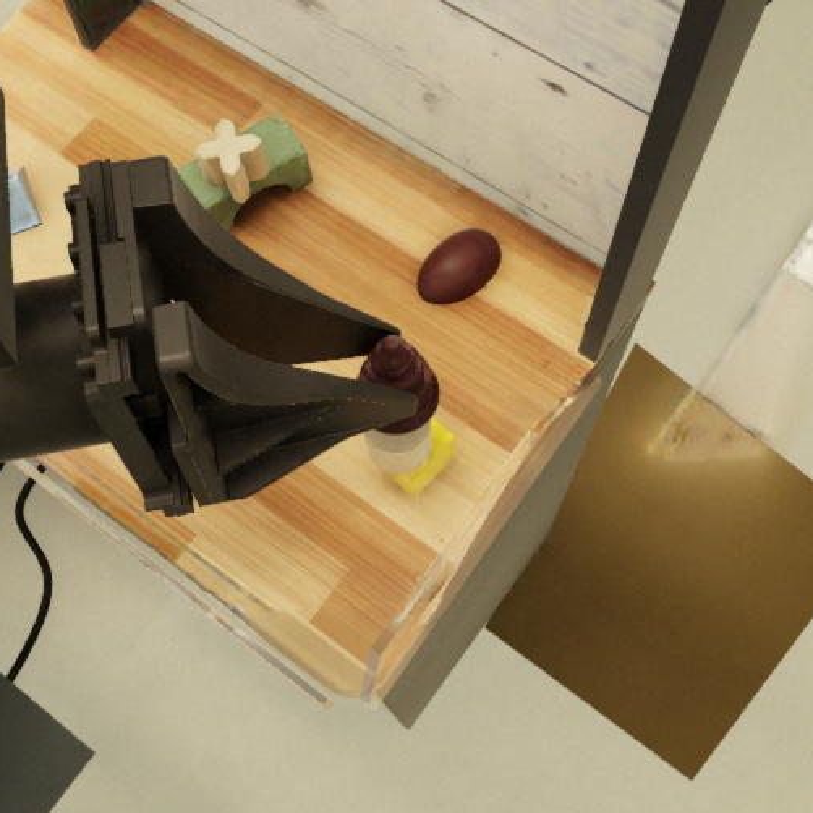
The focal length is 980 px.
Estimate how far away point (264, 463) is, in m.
0.360
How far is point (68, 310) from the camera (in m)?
0.301
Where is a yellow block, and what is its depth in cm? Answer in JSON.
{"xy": [413, 481], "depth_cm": 44.3}
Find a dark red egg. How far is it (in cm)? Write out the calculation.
Pixel: (459, 272)
Endpoints: (425, 301), (492, 235)
Apparent size = √((492 - 425)² + (301 - 235)²) = 94 px
Physical size ≈ 4.7 cm
Distance = focal length × physical size / apparent size = 980 × 4.7 / 94 = 49.0 cm
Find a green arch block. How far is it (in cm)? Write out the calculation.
Pixel: (279, 143)
Endpoints: (268, 116), (280, 184)
Apparent size = √((280 - 268)² + (184 - 116)²) = 69 px
Physical size ≈ 3.5 cm
Distance = focal length × physical size / apparent size = 980 × 3.5 / 69 = 49.7 cm
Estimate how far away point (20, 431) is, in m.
0.307
